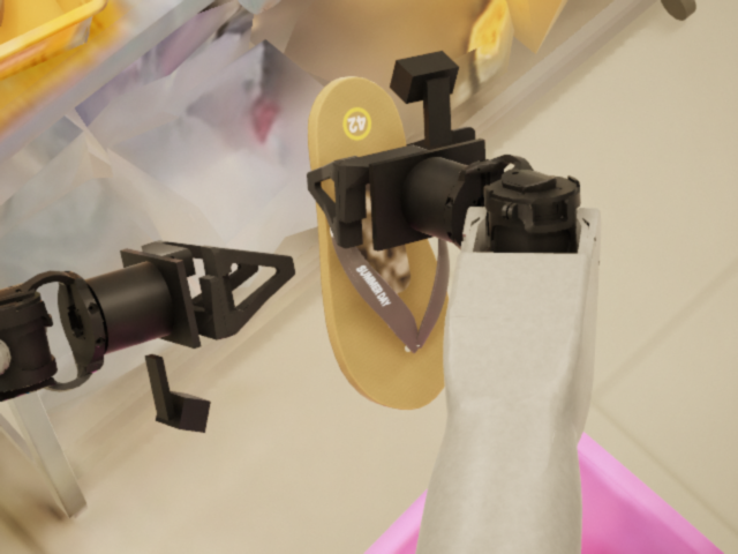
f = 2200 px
Q1. From where this photo was taken, how far away is point (414, 324)?
A1. around 1.70 m

Q2. When you look at this photo, can you tell me which of the two, point (361, 314) or point (514, 356), is positioned farther away from the camera that took it?
A2. point (361, 314)

Q3. Please determine how far apart point (368, 161) and point (148, 316) are.
A3. around 0.20 m

Q4. Say the depth of point (173, 262).
A4. around 1.58 m

